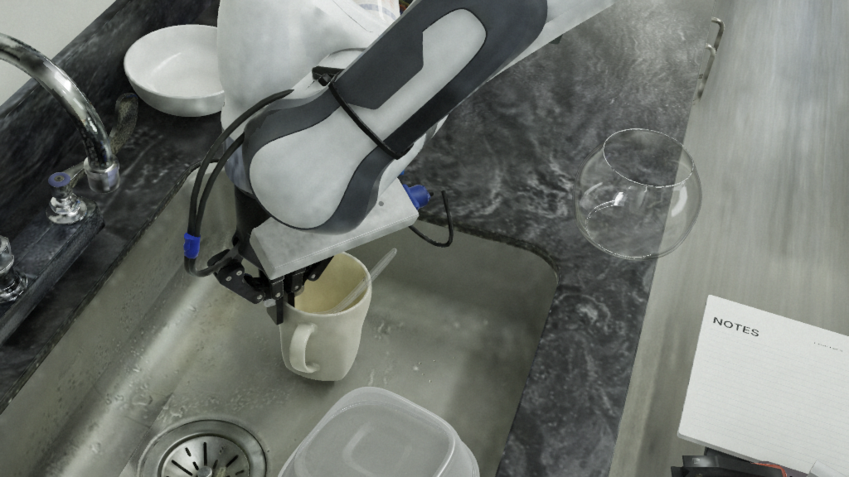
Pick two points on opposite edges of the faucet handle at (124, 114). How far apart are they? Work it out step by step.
Actual size ~ 5.9 cm
Endpoints: (117, 151), (130, 92)
Apparent size = sqrt((130 - 117)**2 + (151 - 92)**2) = 60 px
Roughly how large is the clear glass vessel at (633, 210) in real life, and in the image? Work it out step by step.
Actual size ~ 13.3 cm
Endpoints: (621, 259), (653, 131)
Apparent size = sqrt((653 - 621)**2 + (259 - 131)**2) = 132 px
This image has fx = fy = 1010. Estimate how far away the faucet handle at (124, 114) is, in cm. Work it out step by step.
Distance = focal length * actual size / apparent size = 1010 * 5.9 / 60 = 99.3 cm
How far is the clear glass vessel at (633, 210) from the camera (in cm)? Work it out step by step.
Distance = focal length * actual size / apparent size = 1010 * 13.3 / 132 = 101.8 cm
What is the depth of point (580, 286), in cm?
96.3
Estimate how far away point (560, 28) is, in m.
0.571
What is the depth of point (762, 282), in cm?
223.6
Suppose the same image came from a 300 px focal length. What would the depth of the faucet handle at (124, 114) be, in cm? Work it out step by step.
Distance = focal length * actual size / apparent size = 300 * 5.9 / 60 = 29.5 cm
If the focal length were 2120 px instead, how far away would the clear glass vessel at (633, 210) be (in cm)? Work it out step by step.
Distance = focal length * actual size / apparent size = 2120 * 13.3 / 132 = 213.6 cm
